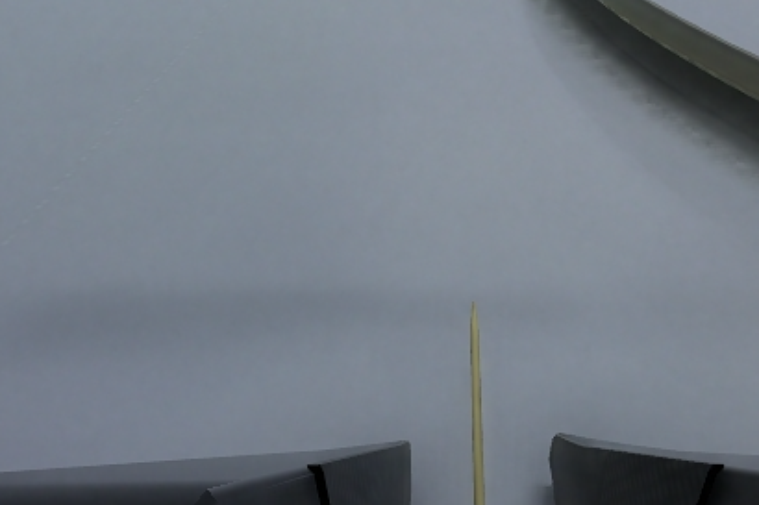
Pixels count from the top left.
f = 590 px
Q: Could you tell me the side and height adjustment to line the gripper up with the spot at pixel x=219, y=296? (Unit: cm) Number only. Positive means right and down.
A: (-5.8, -2.2)
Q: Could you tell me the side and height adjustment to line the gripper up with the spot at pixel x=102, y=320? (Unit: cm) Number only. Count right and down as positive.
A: (-8.1, -1.8)
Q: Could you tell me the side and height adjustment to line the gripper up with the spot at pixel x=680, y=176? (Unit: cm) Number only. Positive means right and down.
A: (+6.0, -5.0)
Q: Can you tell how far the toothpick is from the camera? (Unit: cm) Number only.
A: 12.1
